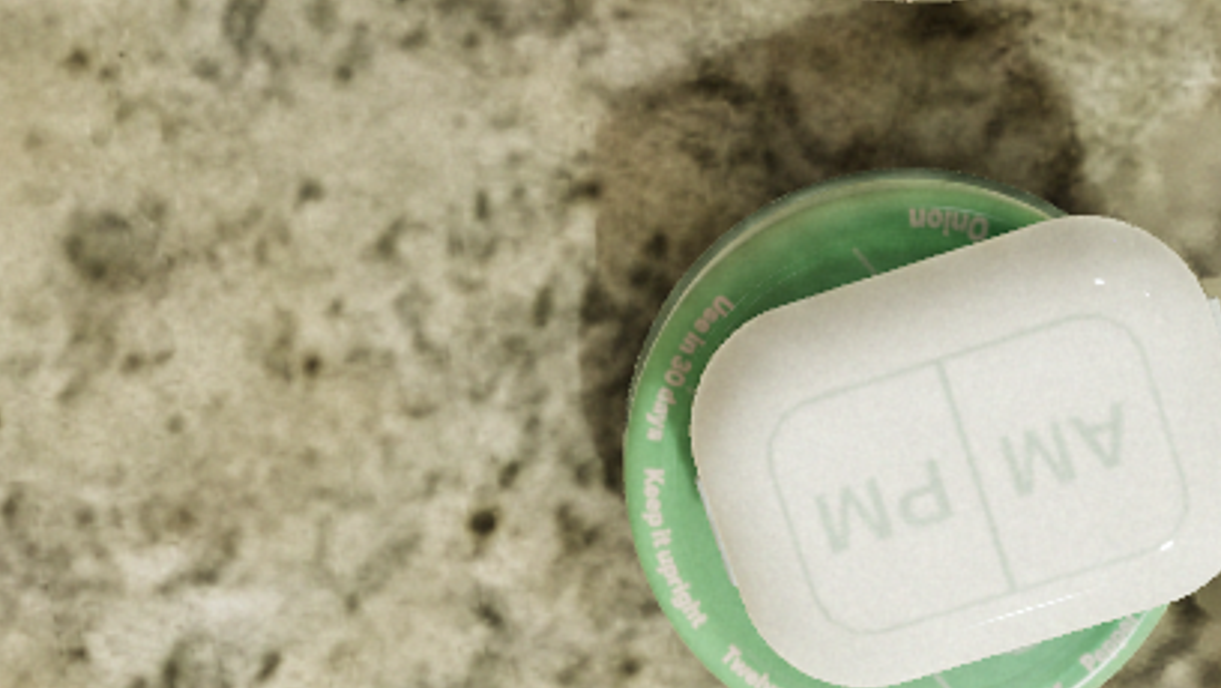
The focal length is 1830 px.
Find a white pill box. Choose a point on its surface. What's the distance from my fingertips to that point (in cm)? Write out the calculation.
Where the fingertips would meet: pixel (826, 643), depth ≈ 10.1 cm
White pill box: pixel (947, 504), depth ≈ 19.9 cm
Forward = object depth − fingertip depth = 19.9 − 10.1 = 9.8 cm
Right of the fingertips ≈ 1.8 cm
Down from the fingertips ≈ 0.5 cm
Straight-line distance = √(forward² + right² + down²) = √(9.8² + 1.8² + 0.5²) = 10.0 cm
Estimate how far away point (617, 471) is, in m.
0.24
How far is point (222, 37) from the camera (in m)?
0.23
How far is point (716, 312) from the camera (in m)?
0.22
